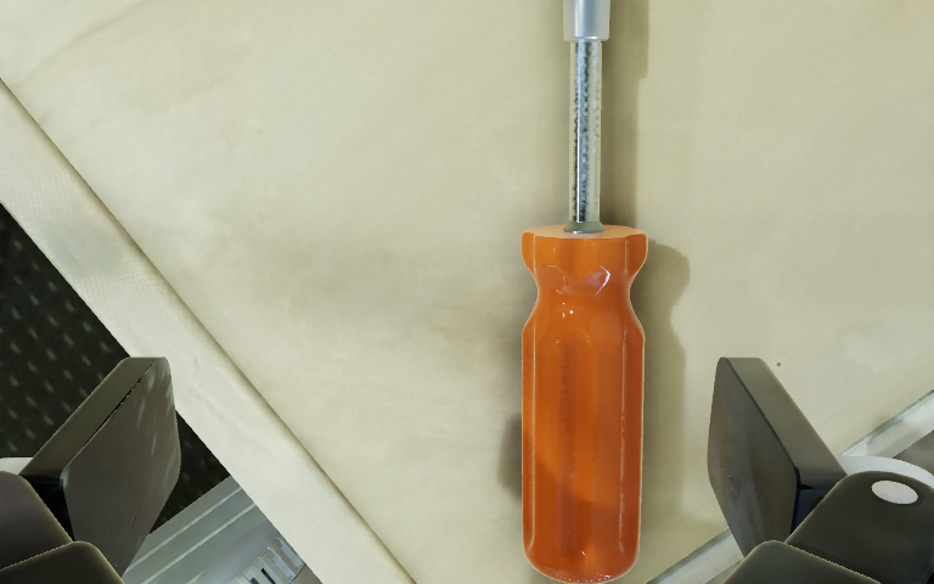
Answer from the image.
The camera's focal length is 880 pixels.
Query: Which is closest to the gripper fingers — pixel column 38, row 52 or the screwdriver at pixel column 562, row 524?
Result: Checking pixel column 38, row 52 against the screwdriver, the one nearer my gripper is the screwdriver.
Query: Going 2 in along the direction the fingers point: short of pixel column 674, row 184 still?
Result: Yes.
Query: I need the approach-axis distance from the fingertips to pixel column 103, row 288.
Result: The forward offset of pixel column 103, row 288 from the gripper's fingertips along the tool axis is 3 in.
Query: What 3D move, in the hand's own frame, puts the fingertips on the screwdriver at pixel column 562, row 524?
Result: Measured from the fingertips in the gripper frame, the screwdriver at pixel column 562, row 524 lies 1 in to the right, 2 in down and 2 in forward.
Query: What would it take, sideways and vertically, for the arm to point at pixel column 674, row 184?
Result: Lining the jaws up with pixel column 674, row 184 requires a translation of 2 in to the right and 1 in up.
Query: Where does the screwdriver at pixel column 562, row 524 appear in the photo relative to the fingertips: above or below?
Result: The screwdriver at pixel column 562, row 524 appears below the fingertips in the photo.
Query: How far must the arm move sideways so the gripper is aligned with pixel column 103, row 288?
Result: The left/right displacement of pixel column 103, row 288 relative to the tool tip is 3 in to the left.
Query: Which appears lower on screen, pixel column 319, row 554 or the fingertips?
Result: Pixel column 319, row 554 is lower in the image.
